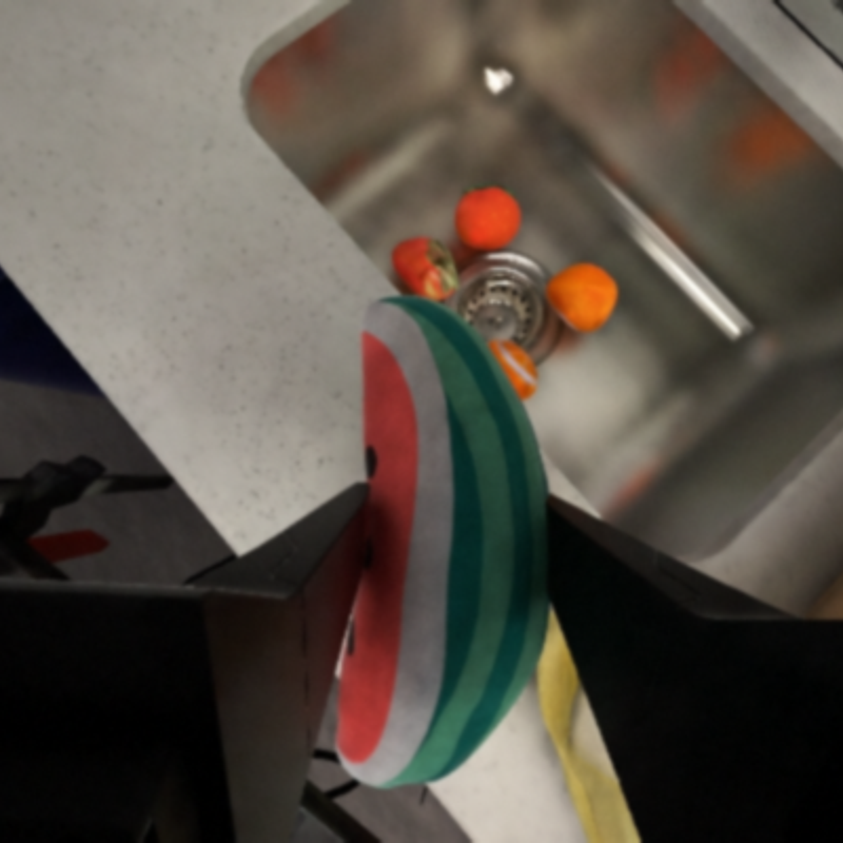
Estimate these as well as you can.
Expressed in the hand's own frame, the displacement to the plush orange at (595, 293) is 0.136 m right, 0.049 m up and 0.241 m forward.
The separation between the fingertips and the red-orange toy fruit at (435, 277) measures 0.271 m.
